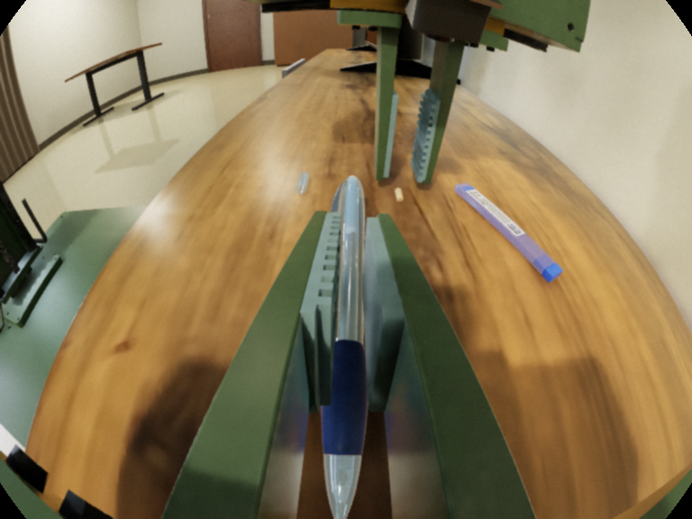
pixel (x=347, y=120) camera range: 9.4 in
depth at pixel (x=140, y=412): 2.5 in
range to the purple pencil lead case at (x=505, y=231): 4.9 in
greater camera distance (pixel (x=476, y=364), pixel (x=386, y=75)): pixel (x=386, y=75)
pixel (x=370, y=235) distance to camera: 2.5 in
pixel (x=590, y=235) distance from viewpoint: 5.4 in
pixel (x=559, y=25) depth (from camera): 2.7 in
